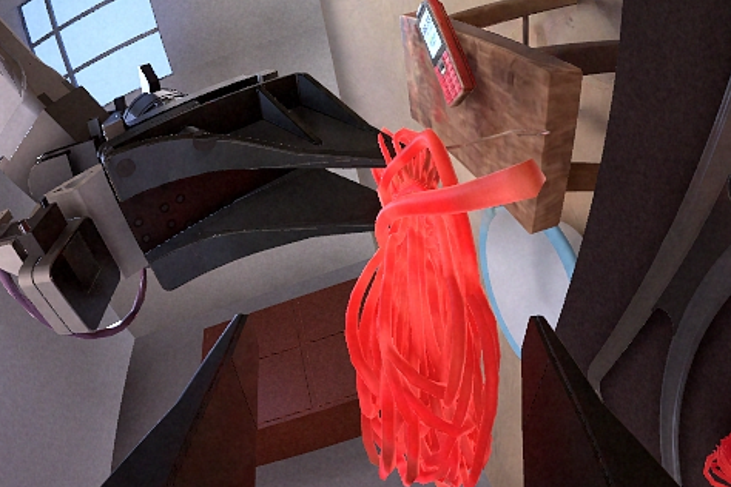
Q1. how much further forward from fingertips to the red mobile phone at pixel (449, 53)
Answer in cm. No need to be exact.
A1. Around 35 centimetres forward.

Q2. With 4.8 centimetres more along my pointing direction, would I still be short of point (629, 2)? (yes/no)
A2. yes

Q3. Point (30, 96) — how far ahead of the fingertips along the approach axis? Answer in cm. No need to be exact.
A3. Something like 12 centimetres.

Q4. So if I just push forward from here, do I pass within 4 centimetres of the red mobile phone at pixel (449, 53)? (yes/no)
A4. no

